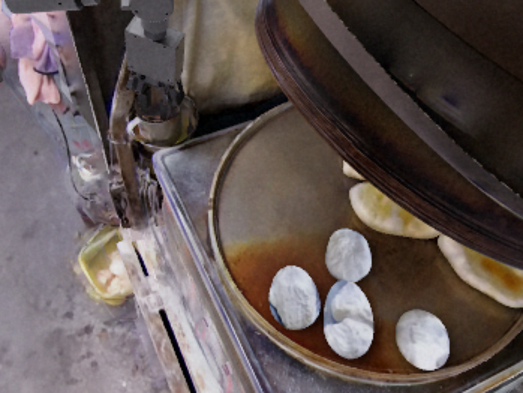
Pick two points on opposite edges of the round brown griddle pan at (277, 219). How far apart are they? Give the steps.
True size ≈ 53.9 cm
Endpoints: (214, 174), (485, 361)
Size in pixels = √((485 − 214)² + (361 − 174)²) = 329 px
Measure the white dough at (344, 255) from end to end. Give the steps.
True size ≈ 7.8 cm
Endpoints: (325, 255), (371, 255)
Size in pixels = 371 − 325 = 46 px
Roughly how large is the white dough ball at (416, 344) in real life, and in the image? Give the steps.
True size ≈ 8.2 cm
Endpoints: (404, 357), (440, 321)
Size in pixels = √((440 − 404)² + (357 − 321)²) = 51 px
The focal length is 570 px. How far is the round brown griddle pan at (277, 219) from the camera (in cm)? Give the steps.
Depth = focal length × true size / size in pixels = 570 × 53.9 / 329 = 93.4 cm
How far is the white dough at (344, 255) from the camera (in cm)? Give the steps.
Depth = focal length × true size / size in pixels = 570 × 7.8 / 46 = 96.7 cm
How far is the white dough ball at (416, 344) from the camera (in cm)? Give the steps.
Depth = focal length × true size / size in pixels = 570 × 8.2 / 51 = 91.6 cm
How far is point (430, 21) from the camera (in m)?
0.543
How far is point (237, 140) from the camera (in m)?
1.085
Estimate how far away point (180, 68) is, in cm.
99.2
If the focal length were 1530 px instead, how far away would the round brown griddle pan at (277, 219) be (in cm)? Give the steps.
Depth = focal length × true size / size in pixels = 1530 × 53.9 / 329 = 250.7 cm
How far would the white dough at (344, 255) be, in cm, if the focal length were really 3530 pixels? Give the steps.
Depth = focal length × true size / size in pixels = 3530 × 7.8 / 46 = 598.6 cm
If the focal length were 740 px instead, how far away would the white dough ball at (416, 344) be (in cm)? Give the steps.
Depth = focal length × true size / size in pixels = 740 × 8.2 / 51 = 119.0 cm
